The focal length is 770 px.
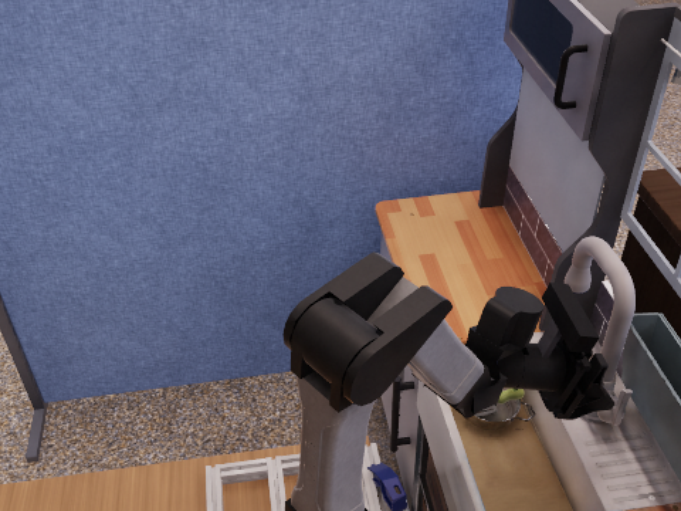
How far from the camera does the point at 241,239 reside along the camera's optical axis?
5.118 feet

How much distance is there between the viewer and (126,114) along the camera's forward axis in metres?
1.34

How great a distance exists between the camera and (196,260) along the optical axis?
1.58m

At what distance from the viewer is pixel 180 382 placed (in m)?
1.80

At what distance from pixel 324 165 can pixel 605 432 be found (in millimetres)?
701

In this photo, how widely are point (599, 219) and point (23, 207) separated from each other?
101.9cm

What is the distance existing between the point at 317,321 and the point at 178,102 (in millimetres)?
802

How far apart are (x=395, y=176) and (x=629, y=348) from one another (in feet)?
2.04

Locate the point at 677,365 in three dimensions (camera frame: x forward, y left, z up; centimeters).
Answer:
(99.5, -42.9, -14.0)

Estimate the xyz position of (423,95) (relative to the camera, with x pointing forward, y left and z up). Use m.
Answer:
(1.419, -0.152, 0.293)

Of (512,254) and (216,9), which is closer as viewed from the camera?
(216,9)

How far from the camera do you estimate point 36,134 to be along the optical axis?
133.8 cm

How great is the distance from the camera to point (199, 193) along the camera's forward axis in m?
1.47

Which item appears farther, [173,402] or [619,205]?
[173,402]

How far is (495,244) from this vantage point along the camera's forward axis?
1407mm

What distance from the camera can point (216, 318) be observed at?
5.538 feet

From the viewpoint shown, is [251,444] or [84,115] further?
[251,444]
